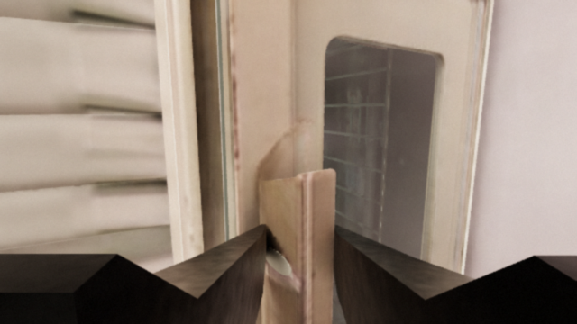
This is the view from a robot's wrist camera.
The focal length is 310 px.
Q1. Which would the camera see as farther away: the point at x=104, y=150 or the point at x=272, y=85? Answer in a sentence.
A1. Comparing the point at x=104, y=150 with the point at x=272, y=85, the object at greater depth is the point at x=104, y=150.

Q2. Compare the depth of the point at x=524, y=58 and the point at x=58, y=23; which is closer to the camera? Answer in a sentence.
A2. For the point at x=524, y=58 versus the point at x=58, y=23, closer to the camera is the point at x=524, y=58.

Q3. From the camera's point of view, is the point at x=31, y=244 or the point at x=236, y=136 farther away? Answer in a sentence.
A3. Comparing how far the point at x=236, y=136 and the point at x=31, y=244 are from the camera, the farther is the point at x=31, y=244.

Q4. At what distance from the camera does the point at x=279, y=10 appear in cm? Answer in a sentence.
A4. Along the camera's viewing axis, the point at x=279, y=10 is 9.8 cm out.

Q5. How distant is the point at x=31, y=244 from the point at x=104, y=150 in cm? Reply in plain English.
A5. Straight-line distance, the point at x=104, y=150 to the point at x=31, y=244: 13.7 cm.

